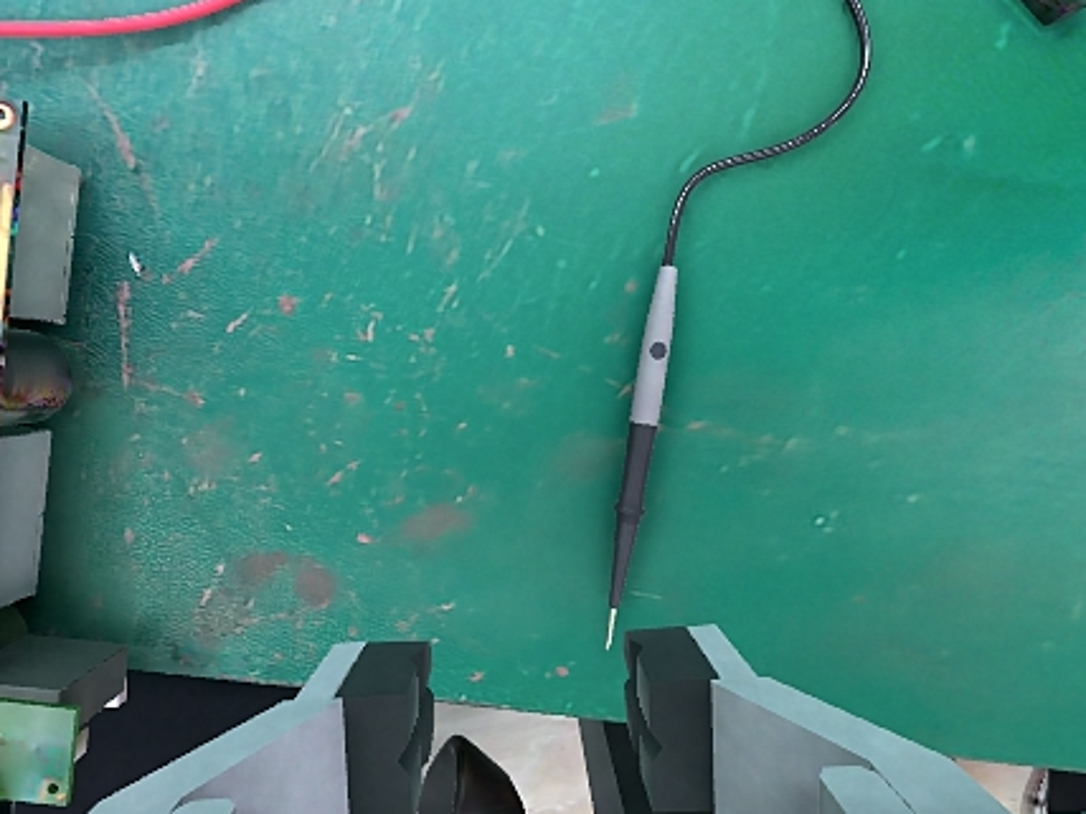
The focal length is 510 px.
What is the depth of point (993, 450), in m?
0.188
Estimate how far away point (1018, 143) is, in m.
0.182
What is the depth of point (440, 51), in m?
0.176
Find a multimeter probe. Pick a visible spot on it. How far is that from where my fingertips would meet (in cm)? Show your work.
Where the fingertips would meet: at (528, 672), depth: about 8.5 cm
Multimeter probe: at (645, 396), depth: about 17.4 cm
Ahead = object depth - fingertip depth = 17.4 - 8.5 = 8.9 cm
Right of the fingertips: about 4.0 cm
Down from the fingertips: about -4.7 cm
Straight-line distance = sqrt(ahead^2 + right^2 + down^2) = sqrt(8.9^2 + 4.0^2 + (-4.7)^2) = 10.8 cm
